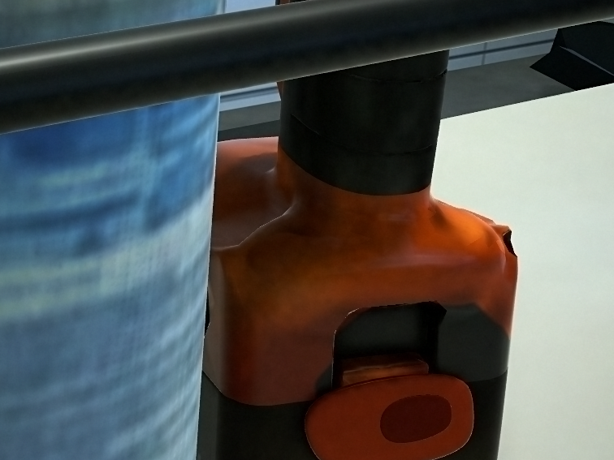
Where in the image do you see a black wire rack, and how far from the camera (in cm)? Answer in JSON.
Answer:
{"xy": [333, 35], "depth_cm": 21.0}

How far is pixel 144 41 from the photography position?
0.195 metres

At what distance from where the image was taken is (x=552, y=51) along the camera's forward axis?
2.555 m

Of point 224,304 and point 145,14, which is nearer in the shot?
point 145,14

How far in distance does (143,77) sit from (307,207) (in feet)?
0.602

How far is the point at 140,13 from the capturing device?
9.91 inches

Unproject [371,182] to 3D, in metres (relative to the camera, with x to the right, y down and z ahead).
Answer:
(0.014, -0.010, 0.367)

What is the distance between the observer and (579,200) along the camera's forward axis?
59.8 centimetres

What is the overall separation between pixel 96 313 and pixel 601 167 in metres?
0.390

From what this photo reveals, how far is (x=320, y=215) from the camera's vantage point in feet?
1.223

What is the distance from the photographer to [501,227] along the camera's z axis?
0.396 m

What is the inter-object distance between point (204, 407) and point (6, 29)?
168 millimetres

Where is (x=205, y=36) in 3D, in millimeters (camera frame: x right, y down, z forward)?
(-12, -23, 199)

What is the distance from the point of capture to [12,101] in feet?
0.602

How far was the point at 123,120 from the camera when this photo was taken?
0.257 metres

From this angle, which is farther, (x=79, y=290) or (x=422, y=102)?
(x=422, y=102)

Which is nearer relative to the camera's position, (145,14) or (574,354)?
(145,14)

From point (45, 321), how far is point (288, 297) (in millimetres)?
112
